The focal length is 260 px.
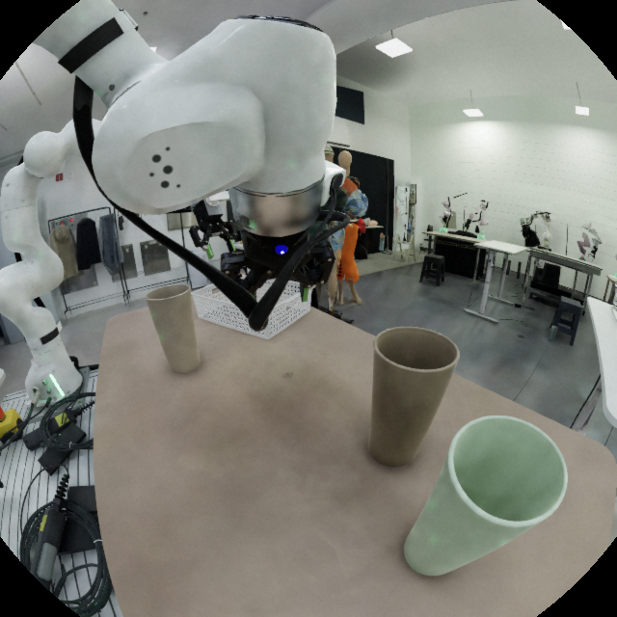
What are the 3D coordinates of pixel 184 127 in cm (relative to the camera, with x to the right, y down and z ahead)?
(-6.3, -9.2, 10.2)

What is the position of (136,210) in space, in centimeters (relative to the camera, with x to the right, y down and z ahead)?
(-11.3, -6.4, 14.0)

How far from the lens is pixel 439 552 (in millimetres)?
114

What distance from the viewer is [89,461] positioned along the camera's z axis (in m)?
0.367

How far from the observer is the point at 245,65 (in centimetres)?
9.8

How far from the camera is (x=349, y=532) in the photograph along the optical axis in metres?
0.198

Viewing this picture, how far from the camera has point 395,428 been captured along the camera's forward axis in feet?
0.795

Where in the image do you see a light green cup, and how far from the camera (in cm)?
(503, 485), 13.8 cm

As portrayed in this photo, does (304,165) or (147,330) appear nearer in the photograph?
(304,165)

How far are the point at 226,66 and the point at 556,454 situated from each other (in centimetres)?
30.8

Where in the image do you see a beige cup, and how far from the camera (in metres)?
(181, 349), 0.444 metres

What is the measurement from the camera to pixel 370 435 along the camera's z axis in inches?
11.27

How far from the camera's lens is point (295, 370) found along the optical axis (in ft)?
1.579

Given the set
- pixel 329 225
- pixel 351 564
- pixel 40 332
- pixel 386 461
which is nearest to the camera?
pixel 351 564

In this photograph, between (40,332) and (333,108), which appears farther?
(40,332)

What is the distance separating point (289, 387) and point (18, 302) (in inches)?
27.21

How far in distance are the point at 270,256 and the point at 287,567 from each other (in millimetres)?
312

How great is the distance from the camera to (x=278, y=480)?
0.869 feet

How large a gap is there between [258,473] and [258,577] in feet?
0.437
